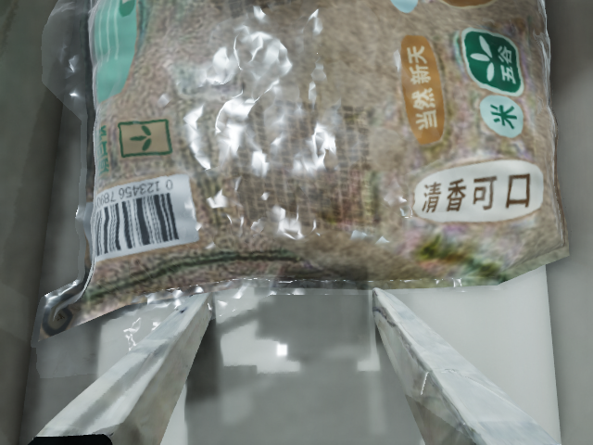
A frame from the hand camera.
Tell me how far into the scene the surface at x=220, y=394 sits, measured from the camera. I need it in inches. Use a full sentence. The depth at the surface at x=220, y=394 is 4.2 in.
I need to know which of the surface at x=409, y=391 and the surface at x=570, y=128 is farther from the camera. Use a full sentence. Ranking the surface at x=409, y=391 and the surface at x=570, y=128 by depth, the farther comes out as the surface at x=570, y=128.
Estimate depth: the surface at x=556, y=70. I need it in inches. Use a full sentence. Relative to the camera, the surface at x=556, y=70 sits at a depth of 4.5 in.
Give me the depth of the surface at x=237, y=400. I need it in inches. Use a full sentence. From the viewpoint of this photo, the surface at x=237, y=400 is 4.2 in away.
